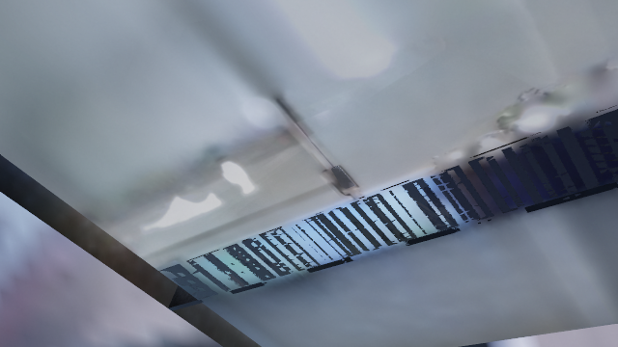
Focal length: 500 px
[request] How far back from the lens is pixel (549, 205)? Answer in a sentence.
[reply] Pixel (549, 205) sits about 183 centimeters away.
[request] How far back from the lens is pixel (583, 195)? Answer in a sentence.
[reply] Pixel (583, 195) sits about 177 centimeters away.
[request] How far back from the lens is pixel (607, 186)? Answer in a sentence.
[reply] Pixel (607, 186) sits about 172 centimeters away.
[request] How far back from the lens is pixel (350, 184)? Answer in a sentence.
[reply] Pixel (350, 184) sits about 195 centimeters away.
[request] How far back from the lens is pixel (431, 238)? Answer in a sentence.
[reply] Pixel (431, 238) sits about 209 centimeters away.
[request] How far back from the lens is pixel (446, 229)? Answer in a sentence.
[reply] Pixel (446, 229) sits about 203 centimeters away.
